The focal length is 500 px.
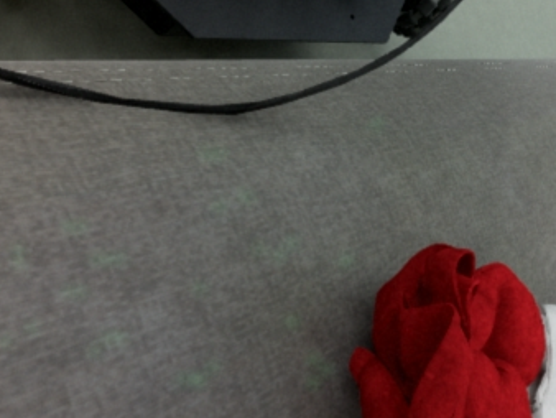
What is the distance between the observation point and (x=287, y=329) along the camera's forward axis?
7.29 inches

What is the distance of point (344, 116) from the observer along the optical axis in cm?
25.3

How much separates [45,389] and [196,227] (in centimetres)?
6.5

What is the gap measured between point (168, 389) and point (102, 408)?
0.74 inches

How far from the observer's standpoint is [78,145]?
0.180 m

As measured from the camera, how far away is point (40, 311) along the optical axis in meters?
0.147

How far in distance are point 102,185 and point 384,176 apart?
0.125m

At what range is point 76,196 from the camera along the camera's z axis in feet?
0.548

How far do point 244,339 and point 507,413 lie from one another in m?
0.105

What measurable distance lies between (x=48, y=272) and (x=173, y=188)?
49mm

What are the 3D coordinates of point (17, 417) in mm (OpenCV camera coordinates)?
(-65, 53, 137)

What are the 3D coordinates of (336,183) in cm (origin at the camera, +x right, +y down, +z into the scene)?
(2.7, -1.1, 22.1)

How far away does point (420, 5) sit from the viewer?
70.6 centimetres

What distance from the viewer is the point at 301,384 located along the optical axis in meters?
0.184

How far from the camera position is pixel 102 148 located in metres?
0.183

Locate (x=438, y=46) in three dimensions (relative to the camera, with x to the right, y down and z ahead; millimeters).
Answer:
(296, -296, 899)

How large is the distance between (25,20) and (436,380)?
20.59 inches

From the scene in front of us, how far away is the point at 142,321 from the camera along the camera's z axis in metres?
0.159
